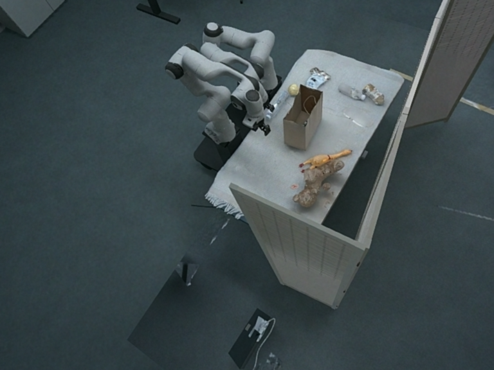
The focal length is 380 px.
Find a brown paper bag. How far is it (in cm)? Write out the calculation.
Position in the image: (292, 125)
Endpoints: (292, 146), (311, 88)
Apparent size = √((311 - 292)² + (146 - 88)²) = 61 px
Real size ≈ 37.9 cm
Distance = focal length · real size / apparent size = 380 · 37.9 / 61 = 236.1 cm
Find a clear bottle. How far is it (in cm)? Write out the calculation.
Position in the image: (341, 86)
Endpoints: (339, 85), (362, 96)
Apparent size = √((362 - 339)² + (96 - 85)²) = 25 px
Real size ≈ 17.3 cm
Distance = focal length · real size / apparent size = 380 · 17.3 / 25 = 263.0 cm
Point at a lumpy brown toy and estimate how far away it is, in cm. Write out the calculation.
Position in the image: (310, 189)
Endpoints: (296, 202), (330, 159)
Apparent size = √((330 - 296)² + (202 - 159)²) = 55 px
Real size ≈ 32.9 cm
Distance = focal length · real size / apparent size = 380 · 32.9 / 55 = 227.3 cm
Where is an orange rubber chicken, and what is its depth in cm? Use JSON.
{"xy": [316, 162], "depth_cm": 233.1}
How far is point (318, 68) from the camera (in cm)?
269.9
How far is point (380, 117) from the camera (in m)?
2.459
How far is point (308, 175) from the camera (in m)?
2.194
